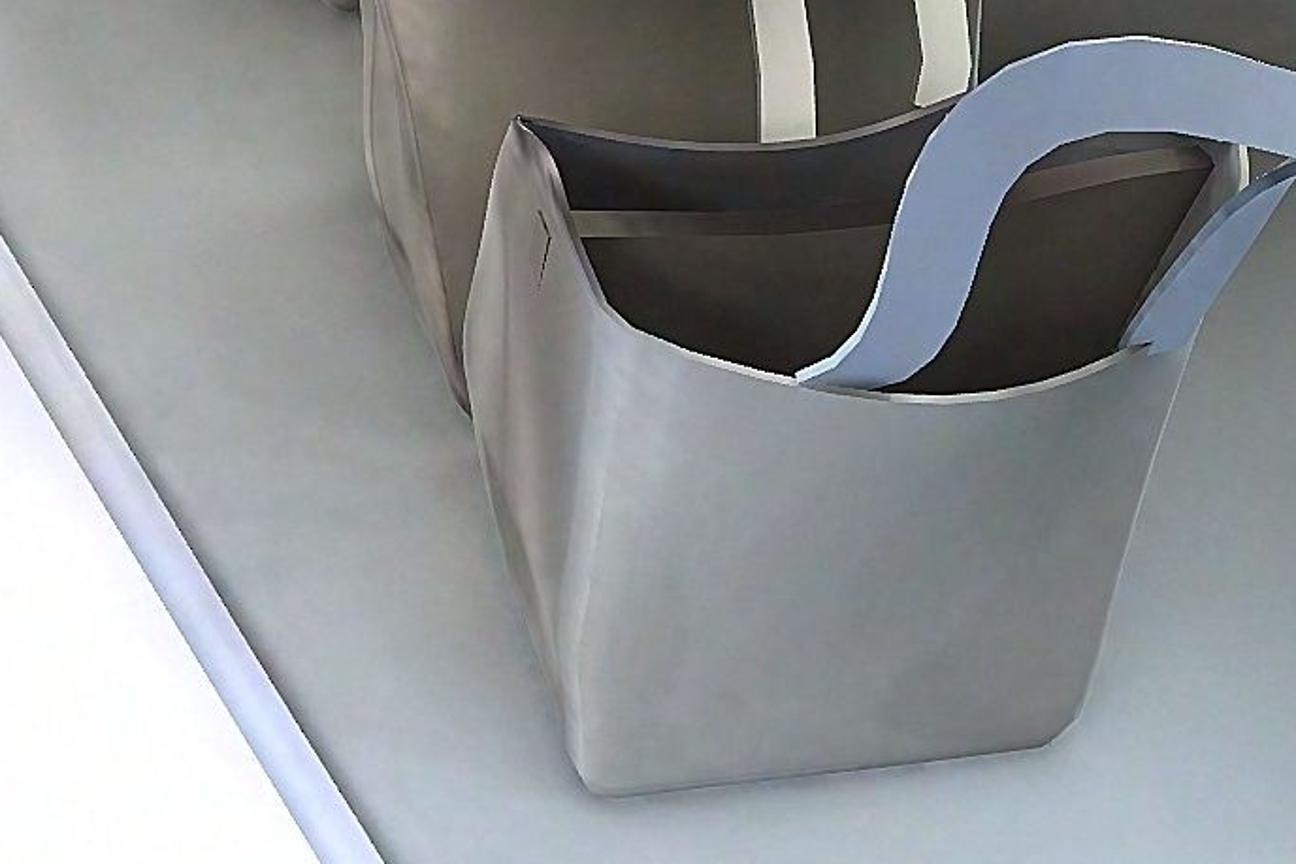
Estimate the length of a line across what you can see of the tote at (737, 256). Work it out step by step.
Real size ≈ 23.2 cm
Edge pixels: (508, 128), (1146, 485)
Size in pixels = √((1146 - 508)² + (485 - 128)²) = 731 px
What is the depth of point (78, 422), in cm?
69.0
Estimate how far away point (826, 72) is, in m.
0.638
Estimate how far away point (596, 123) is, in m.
0.623
